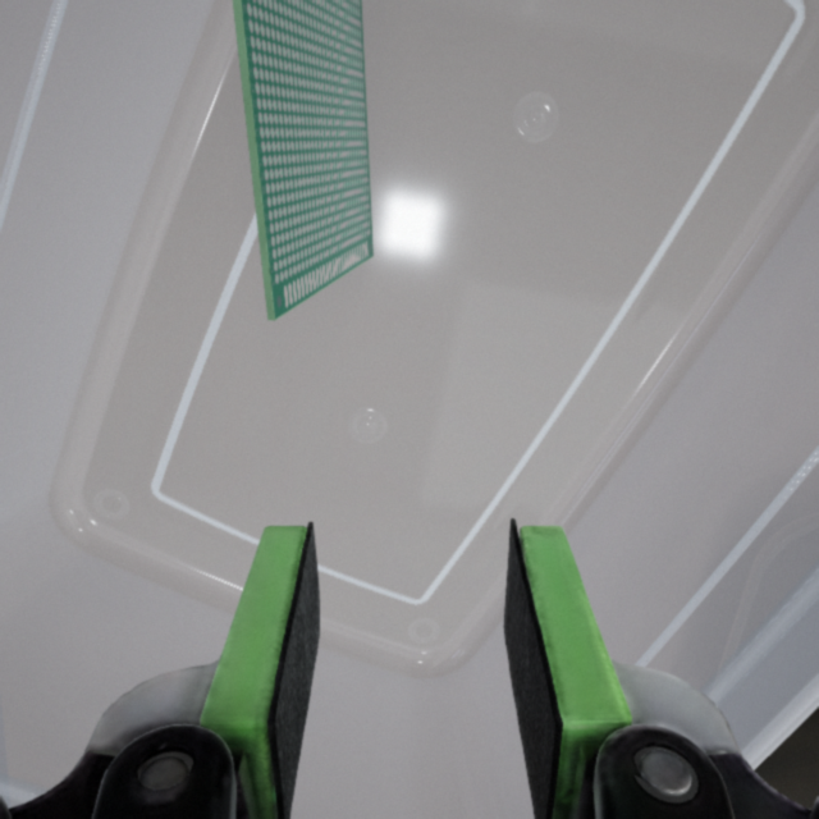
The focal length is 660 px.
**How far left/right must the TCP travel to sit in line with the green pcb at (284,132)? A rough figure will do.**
Centering the tool tip on the green pcb at (284,132) calls for a sideways translation of 3 cm to the left.

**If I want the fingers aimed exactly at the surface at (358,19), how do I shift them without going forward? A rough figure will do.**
Lining up the fingers on the surface at (358,19) means moving them 1 cm to the left and 9 cm up.

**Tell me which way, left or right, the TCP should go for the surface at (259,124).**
The surface at (259,124) lies to the gripper's left.

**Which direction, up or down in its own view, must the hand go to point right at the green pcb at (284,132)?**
To point straight at the green pcb at (284,132), the robot's hand shifts in its camera picture up.

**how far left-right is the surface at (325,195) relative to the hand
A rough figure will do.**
The side-to-side move that centers the gripper on the surface at (325,195) is 2 cm to the left.

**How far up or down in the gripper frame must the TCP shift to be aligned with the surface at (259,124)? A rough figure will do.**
In the gripper's frame, the surface at (259,124) sits relative to its pointing line, up or down, at 7 cm up.

